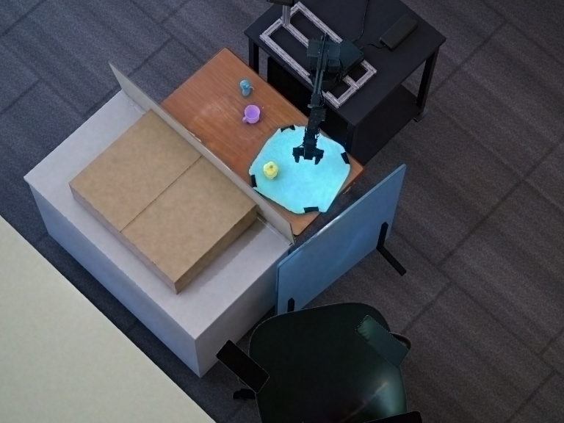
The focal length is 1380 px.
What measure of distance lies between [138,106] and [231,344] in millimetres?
929

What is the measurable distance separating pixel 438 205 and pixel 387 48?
2.606ft

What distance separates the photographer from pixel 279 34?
4.827 m

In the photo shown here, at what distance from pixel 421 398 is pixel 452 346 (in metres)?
0.230

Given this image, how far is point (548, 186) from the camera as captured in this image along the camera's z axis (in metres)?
5.365

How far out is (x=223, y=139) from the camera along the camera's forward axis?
4.653m

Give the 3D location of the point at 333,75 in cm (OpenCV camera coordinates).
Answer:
(17.2, -46.0, 465.7)

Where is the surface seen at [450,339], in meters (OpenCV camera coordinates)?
(0.626, 0.476, 5.130)

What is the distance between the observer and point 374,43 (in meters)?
4.819

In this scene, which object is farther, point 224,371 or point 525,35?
point 525,35

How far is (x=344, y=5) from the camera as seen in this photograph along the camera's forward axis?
4873mm

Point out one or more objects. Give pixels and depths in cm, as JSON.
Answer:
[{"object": "shipping box", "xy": [191, 197], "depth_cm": 454.7}, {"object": "thin upright panel", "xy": [266, 209], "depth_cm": 448.6}]

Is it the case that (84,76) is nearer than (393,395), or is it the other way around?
(393,395)

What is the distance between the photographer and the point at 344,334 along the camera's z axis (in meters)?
4.672

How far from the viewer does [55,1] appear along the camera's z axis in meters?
5.633

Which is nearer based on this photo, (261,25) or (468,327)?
(261,25)

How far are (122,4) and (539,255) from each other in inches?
77.12

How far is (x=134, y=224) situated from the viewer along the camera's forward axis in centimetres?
450.9
